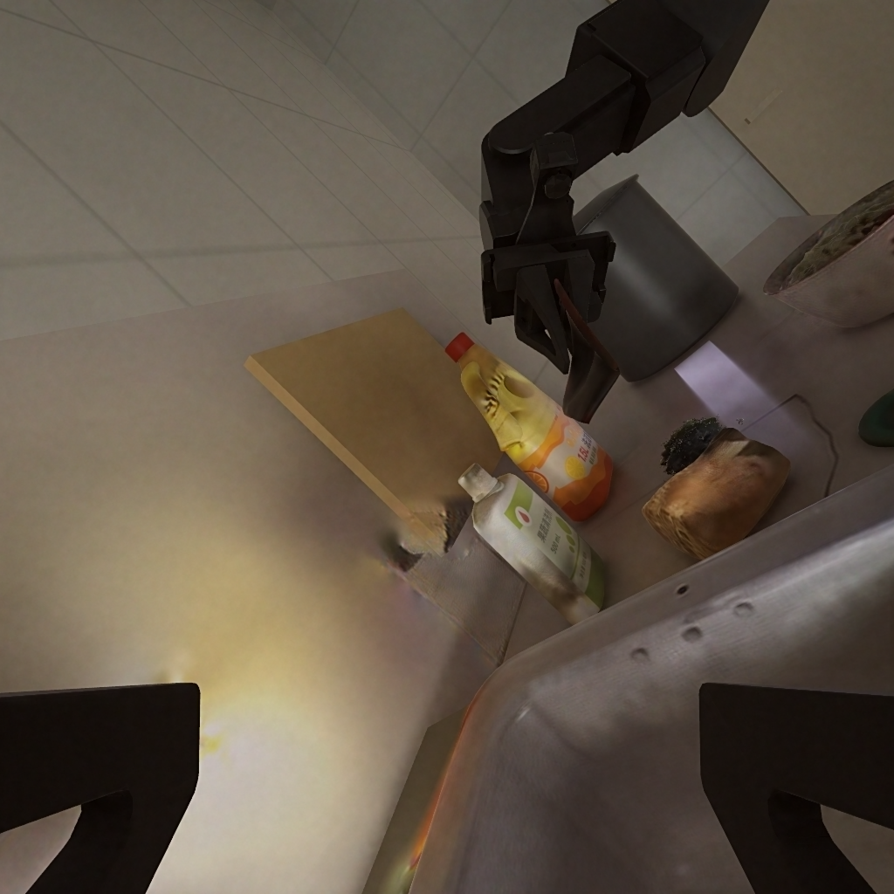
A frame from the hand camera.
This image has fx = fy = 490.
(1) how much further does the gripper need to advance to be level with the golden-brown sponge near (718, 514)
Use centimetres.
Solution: 27.9 cm.
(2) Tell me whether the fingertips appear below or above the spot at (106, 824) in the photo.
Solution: Above.
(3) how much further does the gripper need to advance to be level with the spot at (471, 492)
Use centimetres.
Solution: 39.1 cm.
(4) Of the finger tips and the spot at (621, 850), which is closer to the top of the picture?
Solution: The finger tips.
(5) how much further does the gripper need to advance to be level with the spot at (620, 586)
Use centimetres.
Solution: 37.7 cm.
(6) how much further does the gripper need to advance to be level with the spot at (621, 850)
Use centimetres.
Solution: 24.2 cm.
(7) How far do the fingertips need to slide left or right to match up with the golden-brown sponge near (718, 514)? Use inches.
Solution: 7.5 in to the right.
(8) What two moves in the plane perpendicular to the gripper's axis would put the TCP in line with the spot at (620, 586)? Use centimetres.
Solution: 15.5 cm to the right, then 7.0 cm down.
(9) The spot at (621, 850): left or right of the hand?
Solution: Right.
